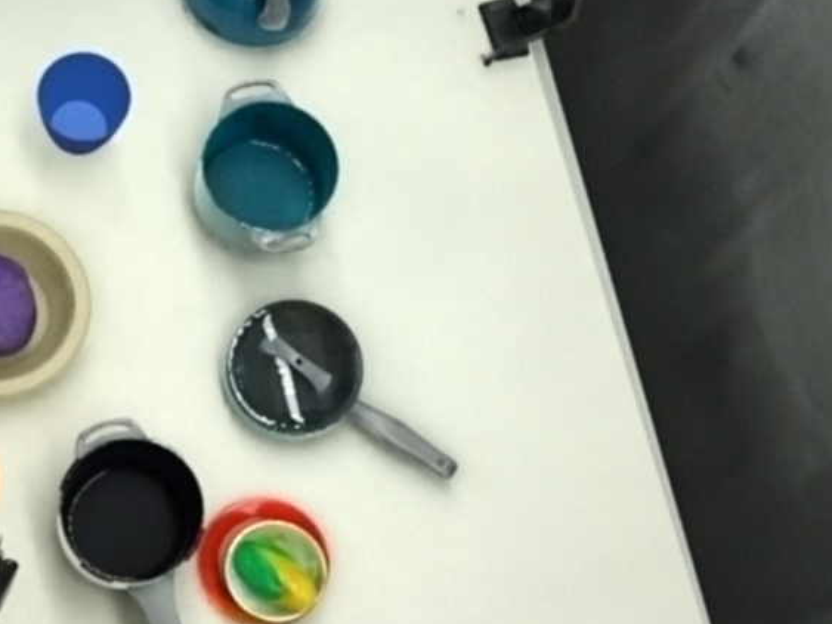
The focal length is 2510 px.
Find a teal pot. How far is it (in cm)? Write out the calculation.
Position in the image: (272, 178)
Edge pixels: (236, 249), (295, 105)
Size in the image = √((295 − 236)² + (249 − 105)²) = 156 px
True size ≈ 13.0 cm
Distance = focal length × true size ÷ size in the image = 2510 × 13.0 ÷ 156 = 209.2 cm
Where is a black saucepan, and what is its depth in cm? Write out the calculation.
Position in the image: (124, 482)
Edge pixels: (59, 537), (194, 550)
Size in the image = √((194 − 59)² + (550 − 537)²) = 136 px
True size ≈ 10.9 cm
Distance = focal length × true size ÷ size in the image = 2510 × 10.9 ÷ 136 = 201.2 cm
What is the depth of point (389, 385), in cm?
208.8
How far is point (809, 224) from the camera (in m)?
2.108
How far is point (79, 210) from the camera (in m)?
2.109
